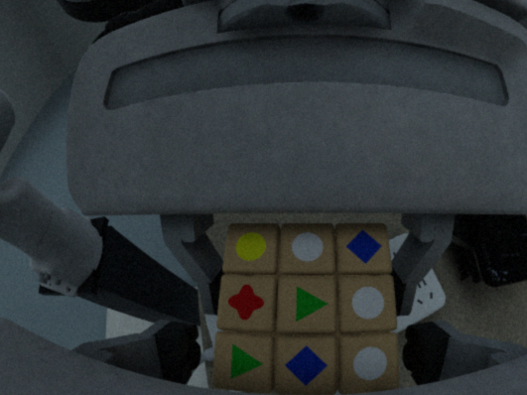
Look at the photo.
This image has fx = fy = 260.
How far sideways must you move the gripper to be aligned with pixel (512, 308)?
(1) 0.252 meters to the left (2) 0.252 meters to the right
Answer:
(2)
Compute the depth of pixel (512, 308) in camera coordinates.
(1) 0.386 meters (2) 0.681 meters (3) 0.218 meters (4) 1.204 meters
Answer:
(3)
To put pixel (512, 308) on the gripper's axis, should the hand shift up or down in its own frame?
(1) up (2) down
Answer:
(2)
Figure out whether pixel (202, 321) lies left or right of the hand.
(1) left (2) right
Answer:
(1)
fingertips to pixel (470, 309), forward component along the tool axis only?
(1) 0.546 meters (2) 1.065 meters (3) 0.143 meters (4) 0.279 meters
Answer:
(3)
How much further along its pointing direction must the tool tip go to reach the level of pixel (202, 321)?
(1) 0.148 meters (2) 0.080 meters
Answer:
(1)
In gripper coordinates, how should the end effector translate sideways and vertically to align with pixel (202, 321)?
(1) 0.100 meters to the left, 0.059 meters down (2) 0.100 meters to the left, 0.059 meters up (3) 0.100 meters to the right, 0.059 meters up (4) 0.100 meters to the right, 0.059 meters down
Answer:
(1)
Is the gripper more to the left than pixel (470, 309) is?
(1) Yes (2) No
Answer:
(1)
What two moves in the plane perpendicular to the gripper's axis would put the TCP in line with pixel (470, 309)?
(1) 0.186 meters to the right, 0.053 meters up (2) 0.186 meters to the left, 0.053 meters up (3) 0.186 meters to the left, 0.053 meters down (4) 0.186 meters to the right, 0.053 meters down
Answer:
(4)
